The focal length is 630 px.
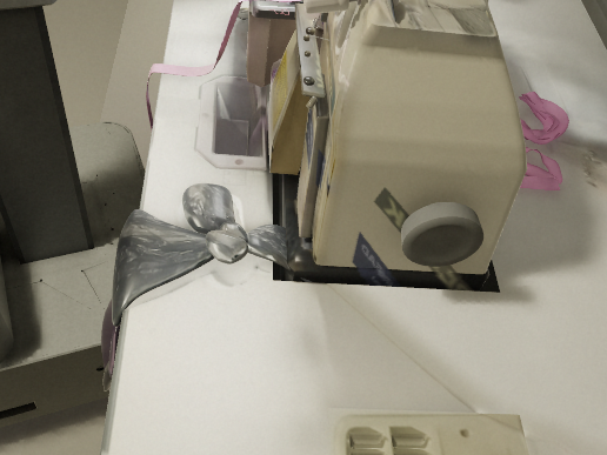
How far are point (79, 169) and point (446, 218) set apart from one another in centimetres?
89.1

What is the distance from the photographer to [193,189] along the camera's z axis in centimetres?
57.6

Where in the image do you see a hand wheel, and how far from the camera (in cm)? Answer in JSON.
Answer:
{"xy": [437, 226], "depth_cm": 47.1}

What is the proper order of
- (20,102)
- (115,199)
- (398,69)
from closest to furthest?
(398,69)
(20,102)
(115,199)

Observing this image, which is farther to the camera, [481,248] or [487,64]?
[481,248]

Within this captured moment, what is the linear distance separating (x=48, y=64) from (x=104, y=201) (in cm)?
38.5

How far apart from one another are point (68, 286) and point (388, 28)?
2.505 ft

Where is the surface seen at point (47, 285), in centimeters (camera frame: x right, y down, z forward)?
(-41.6, 9.4, 101.4)

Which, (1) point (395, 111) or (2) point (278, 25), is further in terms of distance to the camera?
(2) point (278, 25)

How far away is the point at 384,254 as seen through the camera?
540 mm

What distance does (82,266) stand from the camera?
1.04 meters

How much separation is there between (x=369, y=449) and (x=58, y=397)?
748mm

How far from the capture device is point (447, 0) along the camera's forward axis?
0.45 meters

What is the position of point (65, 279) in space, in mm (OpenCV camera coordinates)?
(-390, 85, 1024)

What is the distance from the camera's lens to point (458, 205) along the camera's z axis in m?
0.48

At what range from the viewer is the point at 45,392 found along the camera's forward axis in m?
1.00

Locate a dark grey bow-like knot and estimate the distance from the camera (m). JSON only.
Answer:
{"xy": [138, 273], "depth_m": 0.517}

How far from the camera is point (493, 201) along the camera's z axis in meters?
0.51

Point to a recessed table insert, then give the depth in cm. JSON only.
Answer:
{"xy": [225, 98], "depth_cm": 69.7}

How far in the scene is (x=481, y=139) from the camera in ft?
1.54
